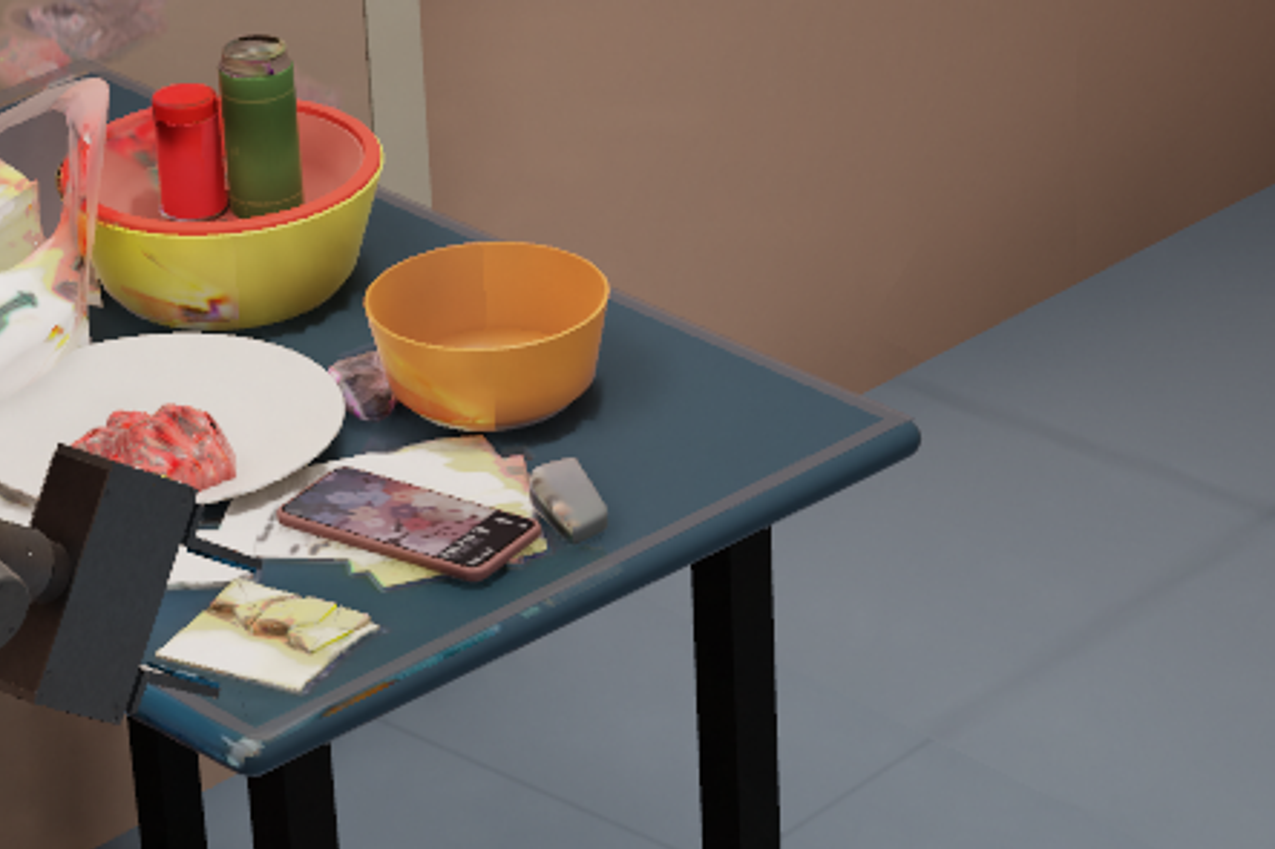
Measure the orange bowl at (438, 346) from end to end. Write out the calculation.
Real span ≈ 15.3 cm
Opposite edges: (374, 336), (600, 336)
Apparent span = 600 − 374 = 226 px
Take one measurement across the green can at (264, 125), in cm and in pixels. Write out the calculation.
Real span ≈ 5.5 cm
Opposite edges: (221, 129), (299, 122)
Apparent span = √((299 − 221)² + (129 − 122)²) = 78 px
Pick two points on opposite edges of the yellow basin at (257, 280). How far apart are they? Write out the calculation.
Real span ≈ 19.1 cm
Opposite edges: (106, 291), (365, 225)
Apparent span = √((365 − 106)² + (291 − 225)²) = 267 px
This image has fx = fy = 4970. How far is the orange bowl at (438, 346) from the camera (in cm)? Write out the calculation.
Depth = focal length × real span ÷ apparent span = 4970 × 15.3 ÷ 226 = 336.5 cm
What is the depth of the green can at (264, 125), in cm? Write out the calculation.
Depth = focal length × real span ÷ apparent span = 4970 × 5.5 ÷ 78 = 350.4 cm
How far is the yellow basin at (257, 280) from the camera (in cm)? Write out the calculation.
Depth = focal length × real span ÷ apparent span = 4970 × 19.1 ÷ 267 = 355.5 cm
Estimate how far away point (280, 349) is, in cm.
347.2
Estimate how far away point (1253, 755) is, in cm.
435.7
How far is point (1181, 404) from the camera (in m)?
4.93
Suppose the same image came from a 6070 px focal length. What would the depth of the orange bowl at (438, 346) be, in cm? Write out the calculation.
Depth = focal length × real span ÷ apparent span = 6070 × 15.3 ÷ 226 = 410.9 cm
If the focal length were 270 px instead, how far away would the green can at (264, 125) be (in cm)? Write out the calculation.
Depth = focal length × real span ÷ apparent span = 270 × 5.5 ÷ 78 = 19.0 cm
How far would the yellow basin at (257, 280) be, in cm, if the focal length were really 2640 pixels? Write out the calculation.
Depth = focal length × real span ÷ apparent span = 2640 × 19.1 ÷ 267 = 188.9 cm
